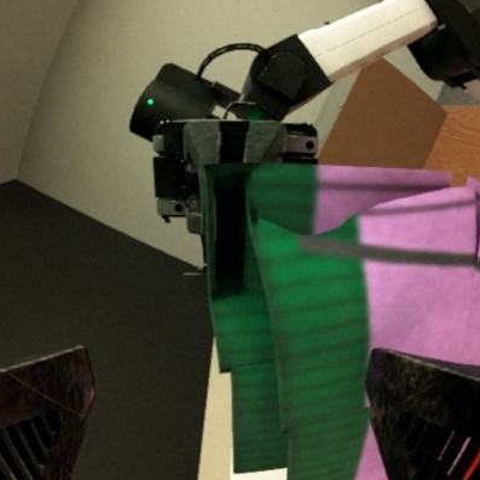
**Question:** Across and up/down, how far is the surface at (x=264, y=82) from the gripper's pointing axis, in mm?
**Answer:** right: 26 millimeters, then up: 129 millimeters

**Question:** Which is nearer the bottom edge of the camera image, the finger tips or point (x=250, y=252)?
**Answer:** the finger tips

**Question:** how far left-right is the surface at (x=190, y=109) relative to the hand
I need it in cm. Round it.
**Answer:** left: 3 centimeters

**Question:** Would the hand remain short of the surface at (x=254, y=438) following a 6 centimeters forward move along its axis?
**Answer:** no

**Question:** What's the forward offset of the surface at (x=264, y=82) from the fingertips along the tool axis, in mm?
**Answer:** roughly 173 millimeters

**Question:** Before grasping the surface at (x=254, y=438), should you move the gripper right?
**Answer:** yes

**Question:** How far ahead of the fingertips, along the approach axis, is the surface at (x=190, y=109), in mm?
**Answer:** roughly 188 millimeters

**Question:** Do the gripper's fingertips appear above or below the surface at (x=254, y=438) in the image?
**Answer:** above

